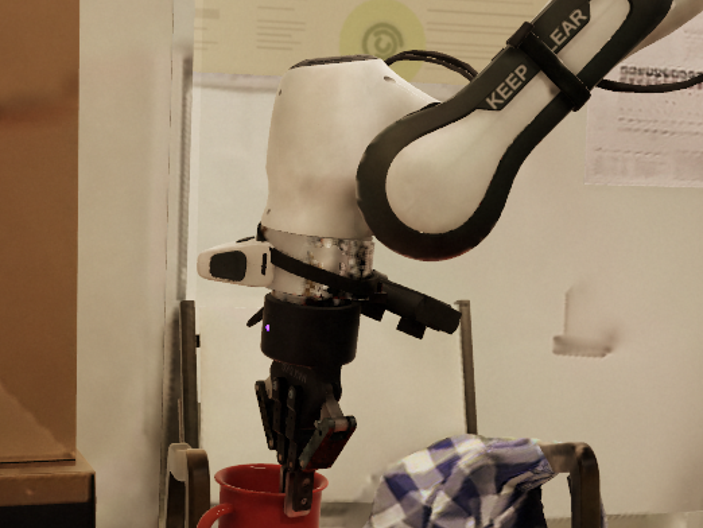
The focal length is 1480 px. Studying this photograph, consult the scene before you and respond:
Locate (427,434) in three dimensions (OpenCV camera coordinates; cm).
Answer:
(11.5, 25.8, 224.5)

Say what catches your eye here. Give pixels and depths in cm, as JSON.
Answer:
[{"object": "red mug", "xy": [253, 517], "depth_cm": 115.4}]

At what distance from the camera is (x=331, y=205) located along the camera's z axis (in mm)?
1082

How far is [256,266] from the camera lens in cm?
110.2

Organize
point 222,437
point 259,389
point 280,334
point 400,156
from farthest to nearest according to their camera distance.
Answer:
point 222,437 > point 259,389 > point 280,334 > point 400,156

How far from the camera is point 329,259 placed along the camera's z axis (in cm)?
108.5

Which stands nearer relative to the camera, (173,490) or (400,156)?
(400,156)

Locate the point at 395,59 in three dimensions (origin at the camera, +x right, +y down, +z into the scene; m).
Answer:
(0.034, -0.160, 1.164)

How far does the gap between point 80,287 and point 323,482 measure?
110.7 centimetres

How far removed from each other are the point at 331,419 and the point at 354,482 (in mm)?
1147

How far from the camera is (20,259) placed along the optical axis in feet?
5.987

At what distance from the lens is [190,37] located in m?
2.230

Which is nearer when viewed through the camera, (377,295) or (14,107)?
(377,295)

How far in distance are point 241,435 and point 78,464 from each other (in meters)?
0.371

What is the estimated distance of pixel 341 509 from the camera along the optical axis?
2.269 m

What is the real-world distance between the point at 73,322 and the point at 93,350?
38.9 centimetres

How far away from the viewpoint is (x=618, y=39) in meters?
0.984

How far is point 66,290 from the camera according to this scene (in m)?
1.846
